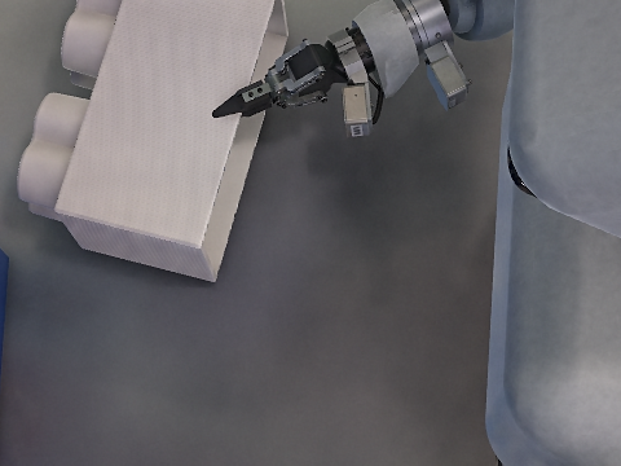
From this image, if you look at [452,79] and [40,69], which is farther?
[40,69]

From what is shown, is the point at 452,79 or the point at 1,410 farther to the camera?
the point at 1,410

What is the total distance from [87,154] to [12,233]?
0.676 feet

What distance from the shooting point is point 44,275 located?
1.717 meters

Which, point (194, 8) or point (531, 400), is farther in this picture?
point (194, 8)

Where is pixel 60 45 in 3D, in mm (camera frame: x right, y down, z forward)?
(-285, -213, 1786)

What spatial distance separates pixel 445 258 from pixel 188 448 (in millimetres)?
344

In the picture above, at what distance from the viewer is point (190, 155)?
1568 mm

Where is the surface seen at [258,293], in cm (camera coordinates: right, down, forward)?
(-5.7, 6.5, 170.1)

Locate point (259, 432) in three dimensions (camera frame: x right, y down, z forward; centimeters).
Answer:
(-5.4, 21.2, 166.2)

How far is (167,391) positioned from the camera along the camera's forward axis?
66.06 inches

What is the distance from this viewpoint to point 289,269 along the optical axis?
5.599 ft

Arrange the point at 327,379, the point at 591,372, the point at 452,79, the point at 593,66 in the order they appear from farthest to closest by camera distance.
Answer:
the point at 327,379 > the point at 452,79 > the point at 591,372 > the point at 593,66

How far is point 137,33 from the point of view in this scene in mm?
1604

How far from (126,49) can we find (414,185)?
35.4 centimetres

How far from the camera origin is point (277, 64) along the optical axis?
156.3 centimetres

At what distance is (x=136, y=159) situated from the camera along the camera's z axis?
1568 mm

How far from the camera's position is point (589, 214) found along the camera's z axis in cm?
67.3

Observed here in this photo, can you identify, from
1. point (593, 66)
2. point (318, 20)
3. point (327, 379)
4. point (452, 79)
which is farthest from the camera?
point (318, 20)

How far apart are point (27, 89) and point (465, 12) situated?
1.713 ft

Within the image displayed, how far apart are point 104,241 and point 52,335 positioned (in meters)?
0.138

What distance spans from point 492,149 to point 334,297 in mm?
242

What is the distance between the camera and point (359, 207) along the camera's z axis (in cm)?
172.1
